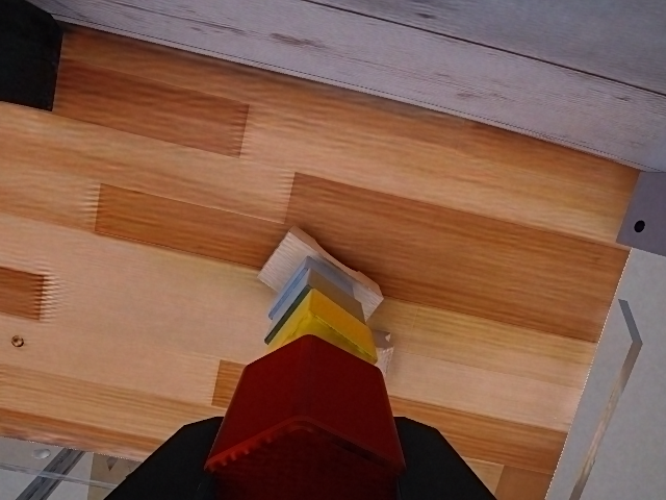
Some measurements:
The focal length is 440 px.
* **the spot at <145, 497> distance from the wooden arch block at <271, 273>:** 15.9 centimeters.
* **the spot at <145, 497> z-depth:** 7.4 centimeters.
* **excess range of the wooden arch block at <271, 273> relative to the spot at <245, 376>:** 11.9 centimeters.
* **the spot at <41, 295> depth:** 26.2 centimeters.
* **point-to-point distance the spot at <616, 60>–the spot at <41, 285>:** 29.3 centimeters.
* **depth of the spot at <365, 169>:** 24.9 centimeters.
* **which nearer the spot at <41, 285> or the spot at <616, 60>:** The spot at <616, 60>.
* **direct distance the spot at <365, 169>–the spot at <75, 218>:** 16.7 centimeters.
